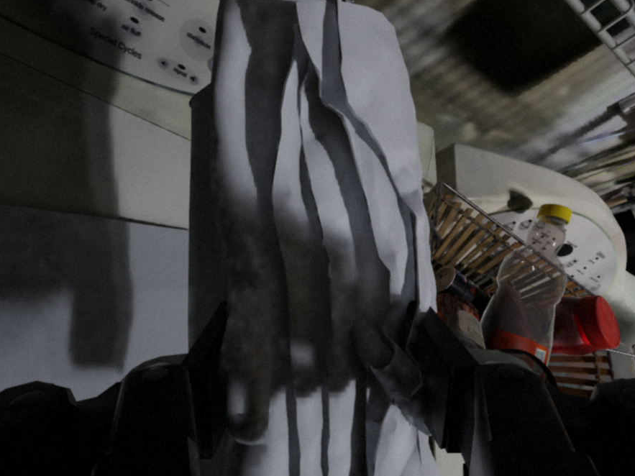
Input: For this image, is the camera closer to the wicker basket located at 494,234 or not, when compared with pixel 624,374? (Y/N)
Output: Y
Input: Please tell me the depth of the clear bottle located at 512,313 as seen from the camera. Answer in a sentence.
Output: The camera's distance to the clear bottle located at 512,313 comes out to 447 mm.
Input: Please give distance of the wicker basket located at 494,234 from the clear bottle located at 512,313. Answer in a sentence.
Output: From the wicker basket located at 494,234 to the clear bottle located at 512,313 it is 100 mm.
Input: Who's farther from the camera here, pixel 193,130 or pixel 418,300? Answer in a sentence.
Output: Comparing pixel 418,300 and pixel 193,130, the more distant object is pixel 193,130.
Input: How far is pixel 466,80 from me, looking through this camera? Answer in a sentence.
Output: The camera's distance to pixel 466,80 comes out to 749 mm.
